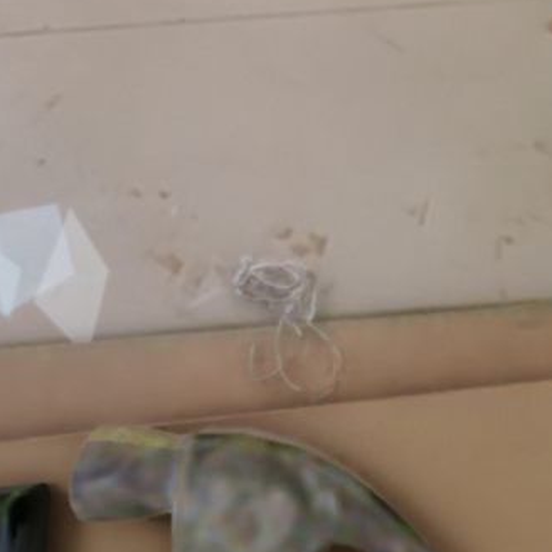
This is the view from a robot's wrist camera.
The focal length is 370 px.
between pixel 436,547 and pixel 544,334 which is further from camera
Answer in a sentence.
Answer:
Pixel 544,334 lies farther out.
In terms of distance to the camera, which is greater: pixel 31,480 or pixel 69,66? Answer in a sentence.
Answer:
My answer is pixel 69,66.
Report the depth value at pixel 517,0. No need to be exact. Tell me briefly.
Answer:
Roughly 26 centimetres from the viewpoint.
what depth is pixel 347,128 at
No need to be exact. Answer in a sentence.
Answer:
The depth is 22 centimetres.
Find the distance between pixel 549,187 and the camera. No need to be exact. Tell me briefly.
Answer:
Roughly 21 centimetres from the viewpoint.
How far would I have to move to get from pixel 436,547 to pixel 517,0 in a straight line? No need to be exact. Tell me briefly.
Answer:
Looks like 33 centimetres.
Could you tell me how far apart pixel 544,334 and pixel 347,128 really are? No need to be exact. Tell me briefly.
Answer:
approx 15 centimetres
